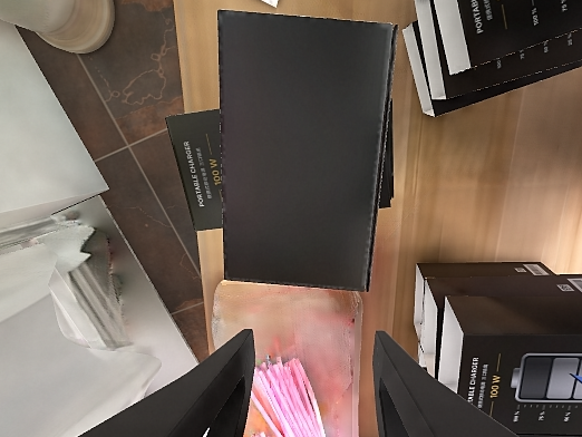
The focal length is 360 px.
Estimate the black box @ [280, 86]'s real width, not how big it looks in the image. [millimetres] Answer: 60 mm
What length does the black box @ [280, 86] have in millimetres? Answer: 97 mm
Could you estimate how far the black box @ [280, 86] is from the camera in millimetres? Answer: 124 mm
